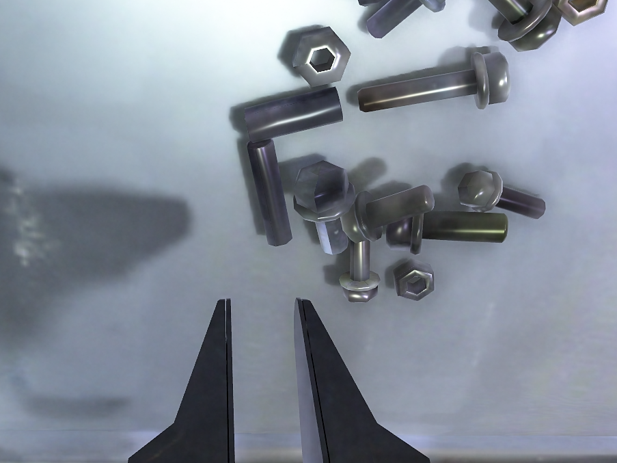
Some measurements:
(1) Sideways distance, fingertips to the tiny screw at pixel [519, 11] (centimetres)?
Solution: Right 4 cm
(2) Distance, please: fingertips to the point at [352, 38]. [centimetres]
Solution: 4 cm
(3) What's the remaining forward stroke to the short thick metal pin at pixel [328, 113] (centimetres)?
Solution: 2 cm
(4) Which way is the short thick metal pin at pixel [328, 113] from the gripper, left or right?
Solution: Right
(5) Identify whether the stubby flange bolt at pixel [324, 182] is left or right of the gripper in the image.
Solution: Right
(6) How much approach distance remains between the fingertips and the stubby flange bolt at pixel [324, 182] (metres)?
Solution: 0.02 m
